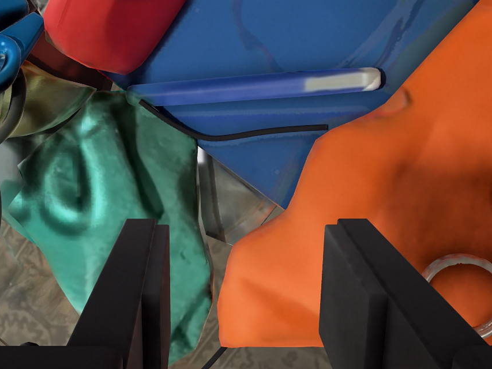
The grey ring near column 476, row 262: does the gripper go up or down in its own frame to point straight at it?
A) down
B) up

A

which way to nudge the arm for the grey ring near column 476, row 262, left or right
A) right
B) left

A

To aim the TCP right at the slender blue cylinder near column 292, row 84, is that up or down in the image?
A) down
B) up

B

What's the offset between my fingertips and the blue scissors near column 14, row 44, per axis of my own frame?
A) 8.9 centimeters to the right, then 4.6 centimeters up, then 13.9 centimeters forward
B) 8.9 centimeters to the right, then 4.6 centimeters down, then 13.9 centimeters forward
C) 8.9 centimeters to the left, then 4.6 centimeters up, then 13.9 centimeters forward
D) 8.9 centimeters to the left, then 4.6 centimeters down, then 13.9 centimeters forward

C

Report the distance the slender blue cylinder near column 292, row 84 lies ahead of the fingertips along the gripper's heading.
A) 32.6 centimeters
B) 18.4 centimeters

B

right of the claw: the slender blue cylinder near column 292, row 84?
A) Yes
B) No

A

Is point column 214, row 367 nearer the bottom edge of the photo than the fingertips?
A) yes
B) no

A

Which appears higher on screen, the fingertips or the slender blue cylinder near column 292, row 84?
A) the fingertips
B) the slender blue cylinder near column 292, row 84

B

